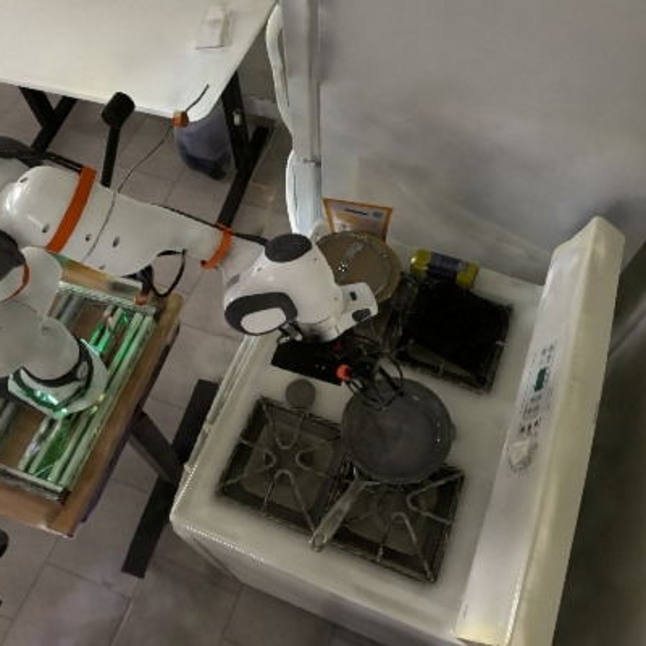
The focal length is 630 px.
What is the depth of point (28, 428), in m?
1.458
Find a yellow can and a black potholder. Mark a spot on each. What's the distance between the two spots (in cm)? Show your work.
Yellow can: pixel (462, 276), depth ≈ 135.1 cm
Black potholder: pixel (456, 318), depth ≈ 131.8 cm
Difference in the image plane ≈ 9.3 cm
Depth difference = 135.1 − 131.8 = 3.3 cm
Total distance = √(difference in the image plane² + depth difference²) = √(9.3² + 3.3²) = 9.9 cm
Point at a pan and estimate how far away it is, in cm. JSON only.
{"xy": [419, 432], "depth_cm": 120.4}
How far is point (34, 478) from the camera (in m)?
1.359
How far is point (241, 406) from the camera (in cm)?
127.0
